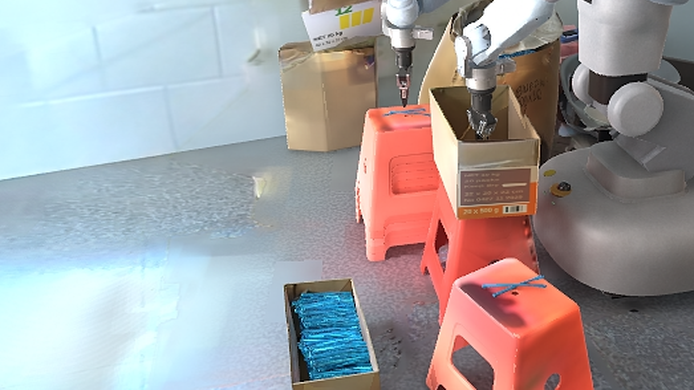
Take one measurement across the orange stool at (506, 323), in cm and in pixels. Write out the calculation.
True size ≈ 31.8 cm
Edges: (442, 323), (582, 323)
Size in pixels = 582 - 442 = 140 px
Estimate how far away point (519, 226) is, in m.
1.863
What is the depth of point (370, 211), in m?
2.175
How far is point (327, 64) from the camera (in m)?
2.784
